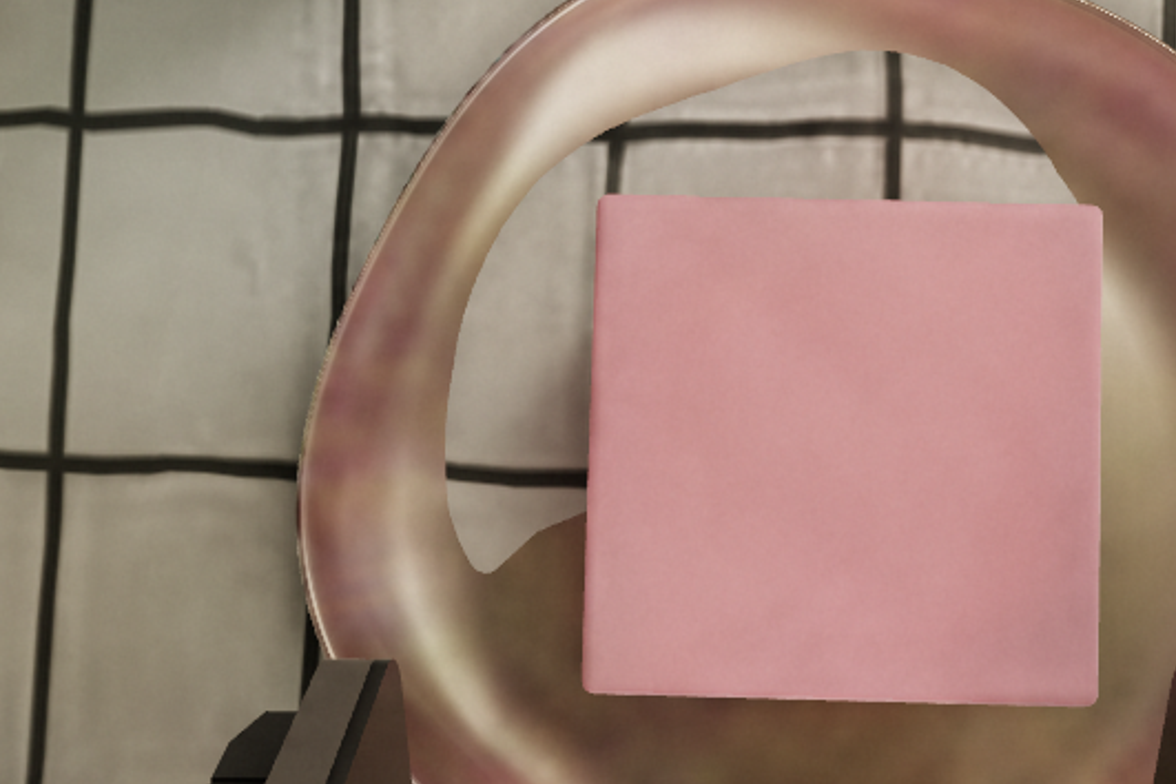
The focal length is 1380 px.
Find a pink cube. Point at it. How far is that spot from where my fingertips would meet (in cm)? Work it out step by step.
Where the fingertips would meet: pixel (782, 718), depth ≈ 14.2 cm
Pink cube: pixel (873, 541), depth ≈ 13.5 cm
Ahead = object depth − fingertip depth = 13.5 − 14.2 = -0.7 cm
Right of the fingertips ≈ 0.8 cm
Down from the fingertips ≈ -1.8 cm
Straight-line distance = √(ahead² + right² + down²) = √((-0.7)² + 0.8² + (-1.8)²) = 2.1 cm
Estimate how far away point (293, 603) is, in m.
0.185
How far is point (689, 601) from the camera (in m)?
0.135
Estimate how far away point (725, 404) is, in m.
0.136
